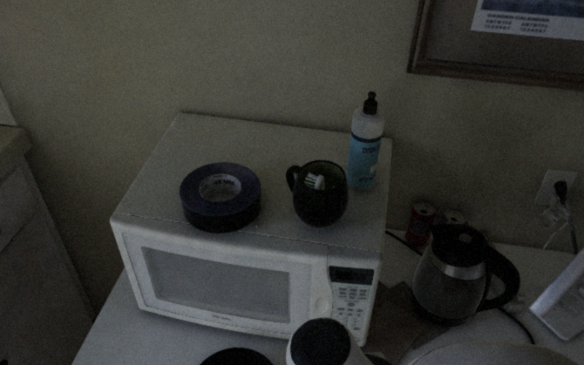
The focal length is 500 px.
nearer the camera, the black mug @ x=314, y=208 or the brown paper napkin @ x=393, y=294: the black mug
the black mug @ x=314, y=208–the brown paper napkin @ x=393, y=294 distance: 44.5 centimeters
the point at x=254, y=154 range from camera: 112.8 centimeters
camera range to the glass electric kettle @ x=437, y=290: 108.8 centimeters
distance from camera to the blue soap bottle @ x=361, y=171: 100.4 centimeters
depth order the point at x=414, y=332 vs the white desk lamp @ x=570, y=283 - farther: the point at x=414, y=332
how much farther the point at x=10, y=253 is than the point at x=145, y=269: 37.7 centimeters
